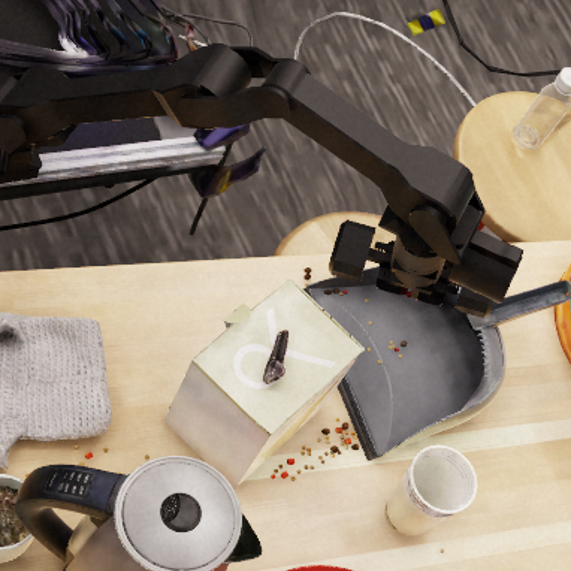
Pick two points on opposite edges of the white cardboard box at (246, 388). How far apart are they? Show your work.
Real span ≈ 21.5 cm
Endpoints: (189, 446), (324, 311)
Span in the image = √((324 - 189)² + (446 - 311)²) = 191 px
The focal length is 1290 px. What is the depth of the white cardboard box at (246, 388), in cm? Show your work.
Depth = focal length · real span / span in the image = 1290 · 21.5 / 191 = 145.2 cm
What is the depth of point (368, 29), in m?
3.133
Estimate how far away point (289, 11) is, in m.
3.073
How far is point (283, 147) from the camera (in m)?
2.897
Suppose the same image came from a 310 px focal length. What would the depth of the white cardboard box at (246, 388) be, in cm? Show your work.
Depth = focal length · real span / span in the image = 310 · 21.5 / 191 = 34.9 cm
